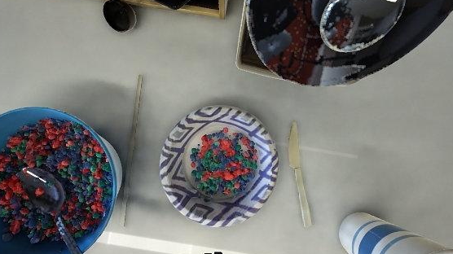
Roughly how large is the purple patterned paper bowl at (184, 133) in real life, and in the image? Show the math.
True size ≈ 14.8 cm
Edges: (219, 105), (219, 226)
Apparent size = 226 - 105 = 121 px
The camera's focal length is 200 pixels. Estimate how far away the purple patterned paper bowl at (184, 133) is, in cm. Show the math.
Depth = focal length × true size / apparent size = 200 × 14.8 / 121 = 24.5 cm
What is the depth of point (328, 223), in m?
0.275
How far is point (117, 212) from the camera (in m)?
0.276
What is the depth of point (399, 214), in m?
0.275
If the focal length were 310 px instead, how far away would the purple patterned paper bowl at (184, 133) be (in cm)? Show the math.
Depth = focal length × true size / apparent size = 310 × 14.8 / 121 = 37.9 cm
